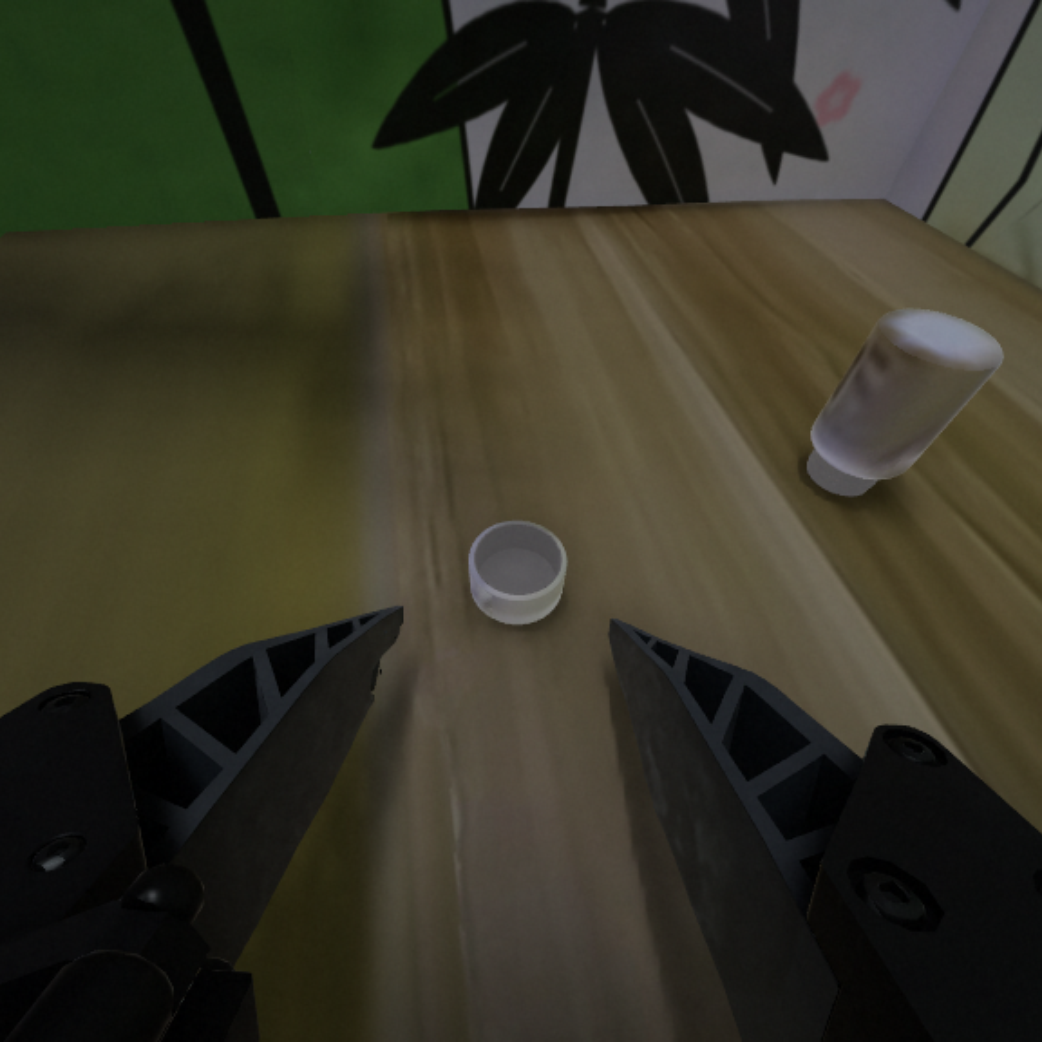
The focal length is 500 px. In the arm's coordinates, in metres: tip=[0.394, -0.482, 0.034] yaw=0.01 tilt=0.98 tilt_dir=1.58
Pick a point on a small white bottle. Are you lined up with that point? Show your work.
Small white bottle: at (907, 391)
Spot straight below the gripper: (505, 657)
Error right in the picture ≈ 0.109 m
Error up in the picture ≈ 0.066 m
Picture right, in the arm's axes = (cos(yaw), sin(yaw)) = (cos(0.01), sin(0.01)) = (1.000, 0.010)
Picture up, in the arm's axes = (-sin(yaw), cos(yaw)) = (-0.010, 1.000)
Move = error right · picture right + error up · picture up = 0.109 · (1.000, 0.010) + 0.066 · (-0.010, 1.000) = (0.108, 0.067) m
Goal = tip + move = (0.394, -0.482) + (0.108, 0.067) = (0.502, -0.415) m
Length of the move = √(0.108² + 0.067²) = 0.127 m
Lined up (within 0.02 m)? 0.127 ≥ 0.02, so no
